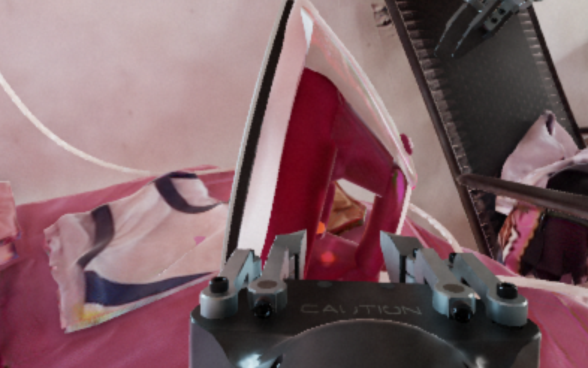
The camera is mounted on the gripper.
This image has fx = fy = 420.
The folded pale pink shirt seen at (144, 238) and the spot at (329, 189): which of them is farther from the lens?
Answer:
the folded pale pink shirt seen at (144, 238)
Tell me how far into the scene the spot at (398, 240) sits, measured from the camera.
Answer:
189 mm
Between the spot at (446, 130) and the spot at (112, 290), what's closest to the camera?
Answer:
the spot at (112, 290)
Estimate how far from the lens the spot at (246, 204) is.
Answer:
255 mm
